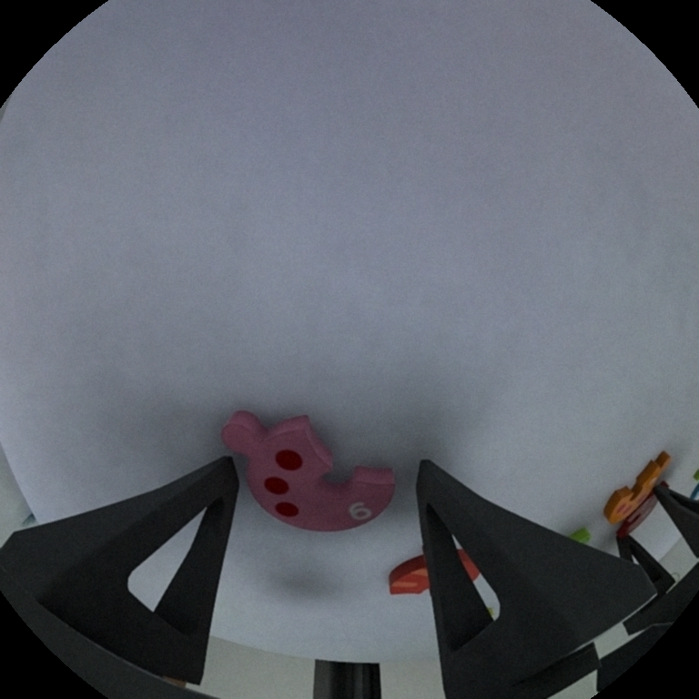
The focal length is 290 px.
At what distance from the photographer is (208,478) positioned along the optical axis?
71 mm

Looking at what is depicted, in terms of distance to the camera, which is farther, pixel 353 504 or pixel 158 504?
pixel 353 504

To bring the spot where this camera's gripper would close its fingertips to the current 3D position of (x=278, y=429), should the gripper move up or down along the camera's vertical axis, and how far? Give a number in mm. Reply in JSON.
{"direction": "up", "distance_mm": 19}

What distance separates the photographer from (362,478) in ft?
0.289

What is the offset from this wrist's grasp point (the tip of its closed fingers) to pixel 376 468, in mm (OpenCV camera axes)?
(17, -2, 1)

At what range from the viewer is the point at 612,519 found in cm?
11.0

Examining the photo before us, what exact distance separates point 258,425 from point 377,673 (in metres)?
0.607

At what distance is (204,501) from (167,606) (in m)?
0.039

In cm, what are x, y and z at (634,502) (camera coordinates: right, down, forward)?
(18.9, 10.2, 10.7)

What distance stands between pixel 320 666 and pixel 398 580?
547mm

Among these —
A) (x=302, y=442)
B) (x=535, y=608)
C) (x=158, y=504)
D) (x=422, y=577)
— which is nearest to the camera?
(x=535, y=608)

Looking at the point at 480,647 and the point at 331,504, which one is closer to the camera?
the point at 480,647

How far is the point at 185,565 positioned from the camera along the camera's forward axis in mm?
61

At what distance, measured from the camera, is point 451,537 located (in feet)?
0.234

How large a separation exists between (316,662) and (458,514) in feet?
2.193

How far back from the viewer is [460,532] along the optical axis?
0.053 metres

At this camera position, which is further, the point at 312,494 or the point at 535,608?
the point at 312,494

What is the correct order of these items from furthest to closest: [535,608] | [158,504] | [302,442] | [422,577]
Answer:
[422,577] → [302,442] → [158,504] → [535,608]

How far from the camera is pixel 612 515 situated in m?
0.108

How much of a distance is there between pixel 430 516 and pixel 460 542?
1.05 inches

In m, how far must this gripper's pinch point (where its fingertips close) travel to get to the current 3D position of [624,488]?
0.185

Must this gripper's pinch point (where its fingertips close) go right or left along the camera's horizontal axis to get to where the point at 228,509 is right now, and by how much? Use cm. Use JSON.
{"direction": "left", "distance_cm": 3.2}

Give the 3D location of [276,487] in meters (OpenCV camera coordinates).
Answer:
(-0.024, 0.046, 0.087)

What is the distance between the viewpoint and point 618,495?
0.105m

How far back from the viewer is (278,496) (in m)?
0.089

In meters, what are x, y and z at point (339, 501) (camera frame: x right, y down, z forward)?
(-0.004, 0.051, 0.089)
